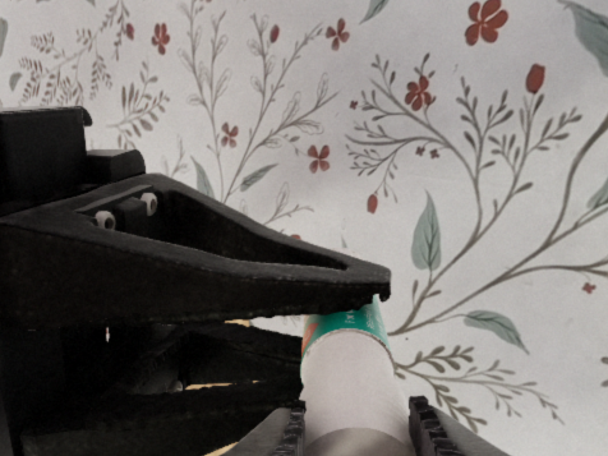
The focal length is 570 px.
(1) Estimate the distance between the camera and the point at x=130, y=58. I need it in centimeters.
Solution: Maybe 35.8 centimetres.
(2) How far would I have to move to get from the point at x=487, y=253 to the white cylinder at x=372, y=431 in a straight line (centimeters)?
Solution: Around 14.9 centimetres, point to point.
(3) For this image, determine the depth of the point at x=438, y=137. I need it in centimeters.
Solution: 22.5 centimetres from the camera.
